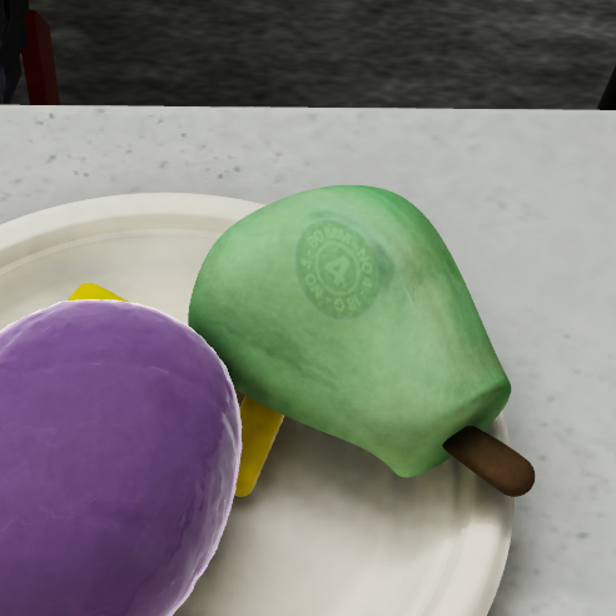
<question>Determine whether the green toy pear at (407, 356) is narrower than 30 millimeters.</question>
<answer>nope</answer>
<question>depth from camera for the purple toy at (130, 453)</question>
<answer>273 millimeters</answer>
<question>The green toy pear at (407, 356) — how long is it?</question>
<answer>80 millimeters</answer>
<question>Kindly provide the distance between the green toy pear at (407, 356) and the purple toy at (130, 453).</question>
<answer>67 millimeters</answer>
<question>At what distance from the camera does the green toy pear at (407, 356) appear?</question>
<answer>294 millimeters</answer>
